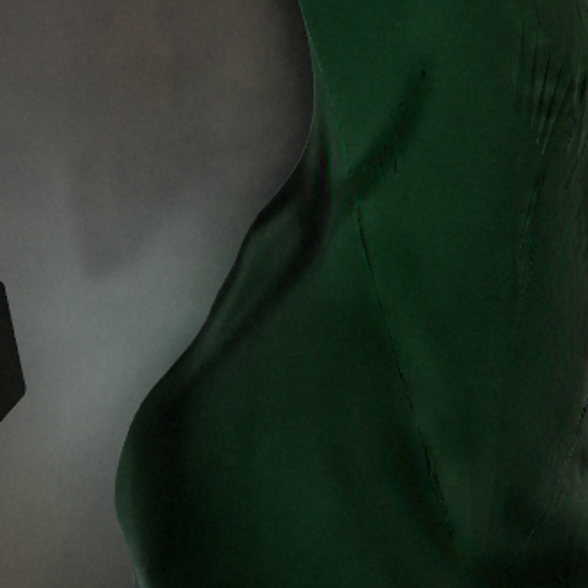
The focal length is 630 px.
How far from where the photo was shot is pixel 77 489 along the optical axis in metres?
0.128

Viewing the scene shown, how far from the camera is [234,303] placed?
0.095m

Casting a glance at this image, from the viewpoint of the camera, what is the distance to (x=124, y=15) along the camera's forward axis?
0.319ft

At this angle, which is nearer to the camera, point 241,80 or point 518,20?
point 518,20

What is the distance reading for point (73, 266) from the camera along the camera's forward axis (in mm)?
112

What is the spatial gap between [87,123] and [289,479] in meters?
0.068

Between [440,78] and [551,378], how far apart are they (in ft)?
0.105

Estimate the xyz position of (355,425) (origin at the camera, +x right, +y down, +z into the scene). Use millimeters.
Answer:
(6, 13, 61)

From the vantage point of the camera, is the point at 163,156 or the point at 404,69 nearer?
the point at 404,69

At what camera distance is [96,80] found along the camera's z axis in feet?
0.330

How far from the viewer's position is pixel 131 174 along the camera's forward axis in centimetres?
10.5

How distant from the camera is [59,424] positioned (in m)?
0.123

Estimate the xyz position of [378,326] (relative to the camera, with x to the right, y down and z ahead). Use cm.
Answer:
(0.9, 0.3, 6.4)

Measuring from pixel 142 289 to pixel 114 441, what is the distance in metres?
0.032

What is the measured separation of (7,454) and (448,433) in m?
0.099

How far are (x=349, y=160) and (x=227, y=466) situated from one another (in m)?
0.040

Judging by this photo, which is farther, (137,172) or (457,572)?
(137,172)

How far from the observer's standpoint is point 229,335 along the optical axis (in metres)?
0.092

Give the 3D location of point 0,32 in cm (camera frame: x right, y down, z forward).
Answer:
(-4.4, -4.0, 9.9)

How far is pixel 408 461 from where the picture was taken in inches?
2.29

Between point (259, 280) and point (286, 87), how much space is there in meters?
0.032
